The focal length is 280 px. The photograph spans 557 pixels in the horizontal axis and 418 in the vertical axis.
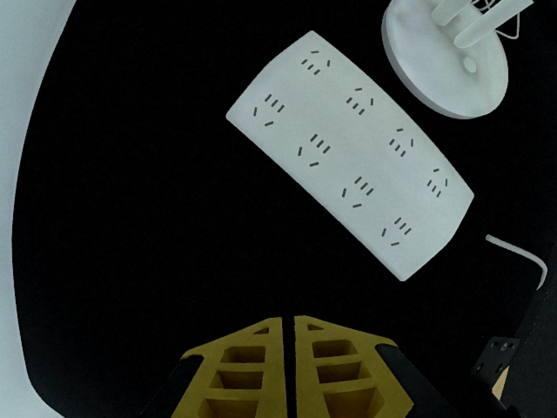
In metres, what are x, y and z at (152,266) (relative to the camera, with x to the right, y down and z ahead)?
(-0.122, 0.055, 0.248)

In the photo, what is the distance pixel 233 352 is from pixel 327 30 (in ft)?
0.860

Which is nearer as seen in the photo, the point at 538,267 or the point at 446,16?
the point at 446,16

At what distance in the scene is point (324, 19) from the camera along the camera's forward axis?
8.64 inches

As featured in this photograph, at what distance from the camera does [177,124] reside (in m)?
0.233

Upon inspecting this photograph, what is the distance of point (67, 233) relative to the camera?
248 millimetres

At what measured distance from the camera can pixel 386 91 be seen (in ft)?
0.740

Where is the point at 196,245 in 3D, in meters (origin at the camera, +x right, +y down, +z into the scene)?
(-0.075, 0.033, 0.244)

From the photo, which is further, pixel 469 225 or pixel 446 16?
pixel 469 225

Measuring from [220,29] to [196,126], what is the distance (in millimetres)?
100

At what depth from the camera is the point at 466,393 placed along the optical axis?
230 millimetres

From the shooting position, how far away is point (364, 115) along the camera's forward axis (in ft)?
0.636

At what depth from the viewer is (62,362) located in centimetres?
26.9

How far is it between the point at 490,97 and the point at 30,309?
2.025 feet

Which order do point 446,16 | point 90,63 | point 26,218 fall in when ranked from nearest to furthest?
point 446,16 → point 90,63 → point 26,218

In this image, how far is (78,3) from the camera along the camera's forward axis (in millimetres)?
218

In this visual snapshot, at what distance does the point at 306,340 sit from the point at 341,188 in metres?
0.150
